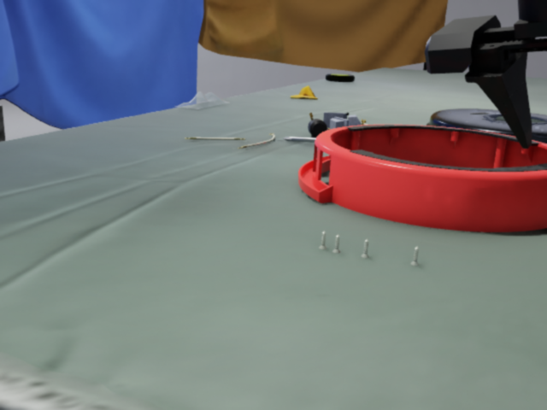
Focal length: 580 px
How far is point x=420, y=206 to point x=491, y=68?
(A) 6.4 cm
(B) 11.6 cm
B
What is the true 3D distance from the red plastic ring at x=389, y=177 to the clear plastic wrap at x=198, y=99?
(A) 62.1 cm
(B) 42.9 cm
A
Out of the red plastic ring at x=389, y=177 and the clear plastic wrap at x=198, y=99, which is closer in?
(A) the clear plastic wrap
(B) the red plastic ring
B
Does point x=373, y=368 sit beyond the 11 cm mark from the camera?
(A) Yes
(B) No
A
